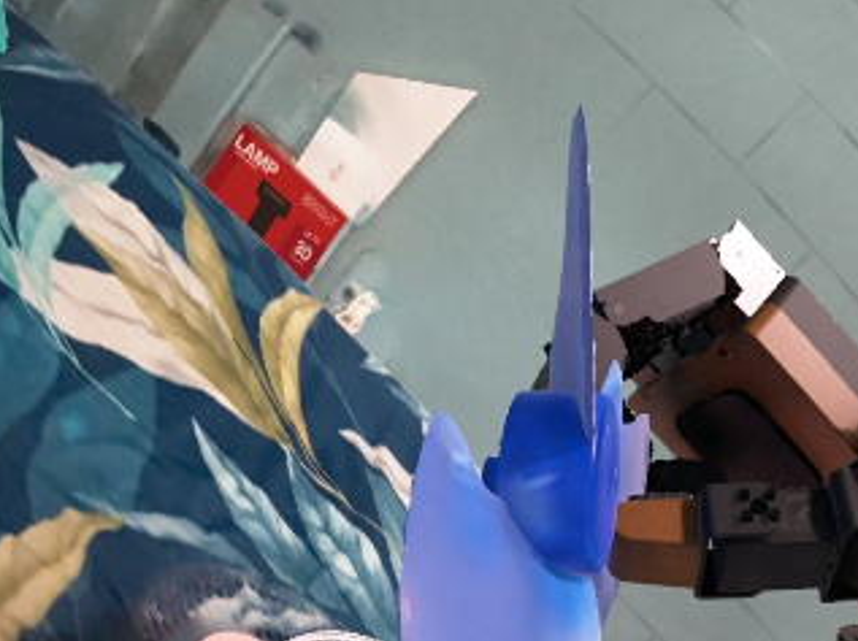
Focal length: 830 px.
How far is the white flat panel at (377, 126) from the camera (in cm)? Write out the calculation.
Real span ≈ 25.0 cm
Edges: (322, 191), (418, 81)
Span in pixels = √((418 − 322)² + (191 − 81)²) = 146 px
Depth = focal length × real span ÷ span in pixels = 830 × 25.0 ÷ 146 = 142.1 cm
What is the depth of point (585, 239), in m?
0.176
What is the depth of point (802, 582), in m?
0.230
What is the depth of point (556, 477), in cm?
18.9
